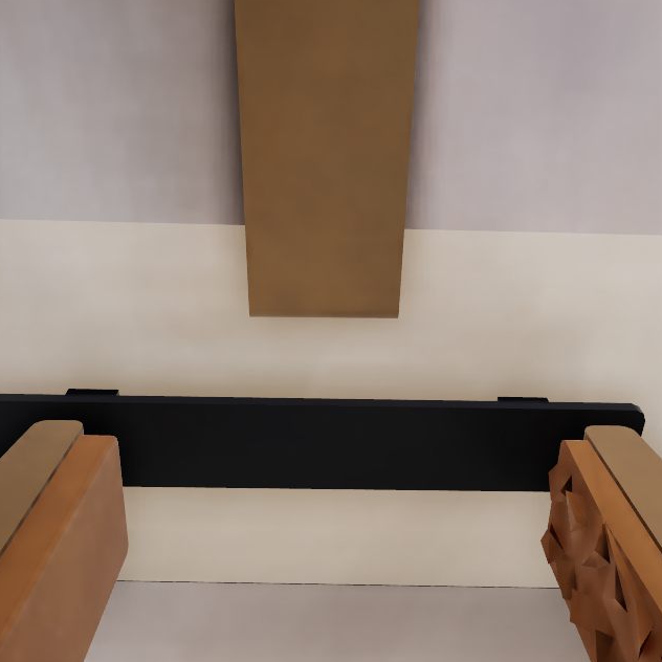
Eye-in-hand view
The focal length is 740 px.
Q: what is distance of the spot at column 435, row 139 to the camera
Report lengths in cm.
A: roughly 6.7 cm
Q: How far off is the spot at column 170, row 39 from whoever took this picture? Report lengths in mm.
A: roughly 63 mm
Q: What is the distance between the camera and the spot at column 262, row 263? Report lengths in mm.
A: roughly 63 mm
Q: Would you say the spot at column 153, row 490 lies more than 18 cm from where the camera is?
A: no
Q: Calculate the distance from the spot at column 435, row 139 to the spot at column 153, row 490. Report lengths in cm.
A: roughly 4.8 cm
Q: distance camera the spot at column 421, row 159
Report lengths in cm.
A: roughly 6.8 cm
